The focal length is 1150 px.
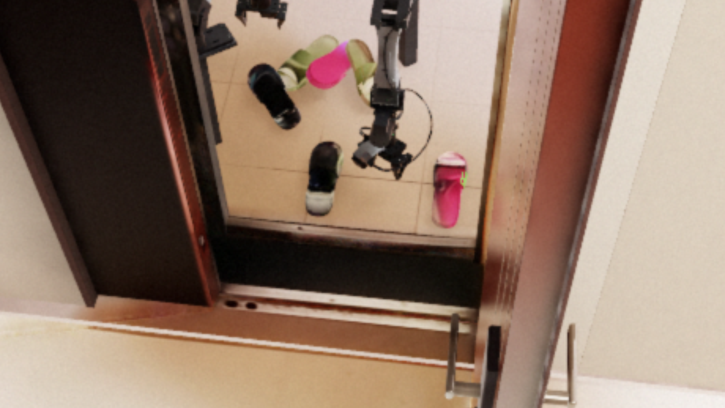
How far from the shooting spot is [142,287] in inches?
114.83

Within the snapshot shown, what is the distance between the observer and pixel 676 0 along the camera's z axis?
1.805 metres

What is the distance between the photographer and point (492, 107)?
8.261 feet

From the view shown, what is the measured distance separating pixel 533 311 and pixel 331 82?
2011 mm

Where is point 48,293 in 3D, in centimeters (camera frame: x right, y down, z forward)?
(-80.3, 23.0, 295.5)

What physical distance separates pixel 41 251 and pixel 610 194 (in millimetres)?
1376

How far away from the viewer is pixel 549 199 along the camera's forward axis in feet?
3.923

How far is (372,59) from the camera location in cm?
340.9

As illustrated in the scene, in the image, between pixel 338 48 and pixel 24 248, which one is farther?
pixel 338 48

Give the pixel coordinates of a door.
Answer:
(528, 279)

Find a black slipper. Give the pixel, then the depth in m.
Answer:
(327, 167), 3.147 m

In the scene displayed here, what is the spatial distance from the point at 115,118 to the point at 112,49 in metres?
0.214

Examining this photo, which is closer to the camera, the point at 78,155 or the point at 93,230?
the point at 78,155

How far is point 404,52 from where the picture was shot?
3.387 metres

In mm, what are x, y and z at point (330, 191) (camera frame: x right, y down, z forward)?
(-88, -35, 3156)

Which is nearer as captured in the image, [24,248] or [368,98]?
[24,248]

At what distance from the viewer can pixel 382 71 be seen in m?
2.894

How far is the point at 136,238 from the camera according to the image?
2729 mm

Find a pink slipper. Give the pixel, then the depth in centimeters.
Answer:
(445,202), 312.8 centimeters

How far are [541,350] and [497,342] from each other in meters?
0.167
